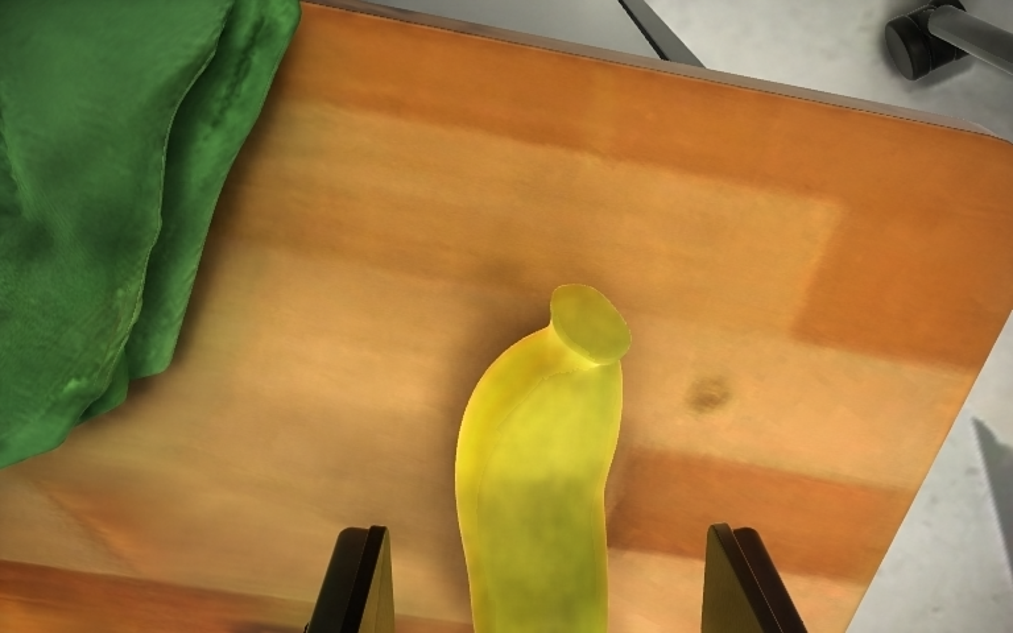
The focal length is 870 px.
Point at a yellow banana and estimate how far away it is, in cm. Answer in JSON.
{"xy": [524, 408], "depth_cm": 14.8}
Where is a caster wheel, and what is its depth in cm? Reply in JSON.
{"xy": [912, 52], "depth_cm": 65.6}
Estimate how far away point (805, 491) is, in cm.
19.2
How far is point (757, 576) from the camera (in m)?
0.119
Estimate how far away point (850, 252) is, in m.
0.166
